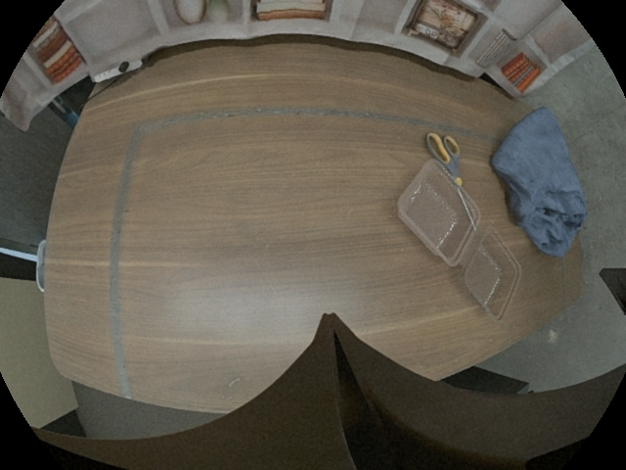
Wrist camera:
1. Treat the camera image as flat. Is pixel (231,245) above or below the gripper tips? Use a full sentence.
In the camera image, pixel (231,245) is above the gripper tips.
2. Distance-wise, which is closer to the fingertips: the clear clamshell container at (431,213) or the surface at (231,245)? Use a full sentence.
The hand is nearer to either the clear clamshell container at (431,213) or the surface at (231,245), and that one is the surface at (231,245).
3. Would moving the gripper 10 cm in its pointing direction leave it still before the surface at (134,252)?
Yep
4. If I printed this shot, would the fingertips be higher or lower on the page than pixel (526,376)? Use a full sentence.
In the shot, the fingertips appear higher than pixel (526,376).
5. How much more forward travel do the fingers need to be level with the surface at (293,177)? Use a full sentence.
Along where the gripper points, the separation between its tips and the surface at (293,177) is 25.3 cm.
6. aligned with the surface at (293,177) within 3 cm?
Nope
